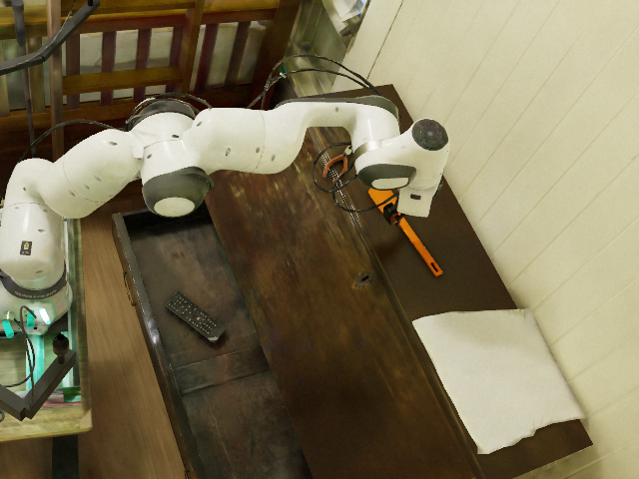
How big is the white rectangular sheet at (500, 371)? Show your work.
Actual span ≈ 29.1 cm
Edges: (469, 311), (533, 435)
Span in pixels = √((533 - 469)² + (435 - 311)²) = 140 px
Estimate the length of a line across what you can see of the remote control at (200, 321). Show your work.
Actual span ≈ 16.2 cm
Edges: (170, 298), (220, 337)
Span in pixels = √((220 - 170)² + (337 - 298)²) = 63 px
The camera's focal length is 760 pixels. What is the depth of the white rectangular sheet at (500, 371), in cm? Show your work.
Distance = focal length · actual span / span in pixels = 760 · 29.1 / 140 = 158.0 cm
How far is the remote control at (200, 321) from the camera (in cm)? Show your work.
Distance = focal length · actual span / span in pixels = 760 · 16.2 / 63 = 195.4 cm
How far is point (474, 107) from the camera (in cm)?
175.7
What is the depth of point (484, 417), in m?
1.567
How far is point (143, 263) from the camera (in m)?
1.971
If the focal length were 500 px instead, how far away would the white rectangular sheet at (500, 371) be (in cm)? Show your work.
Distance = focal length · actual span / span in pixels = 500 · 29.1 / 140 = 103.9 cm
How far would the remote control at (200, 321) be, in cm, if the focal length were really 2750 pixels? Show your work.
Distance = focal length · actual span / span in pixels = 2750 · 16.2 / 63 = 707.1 cm
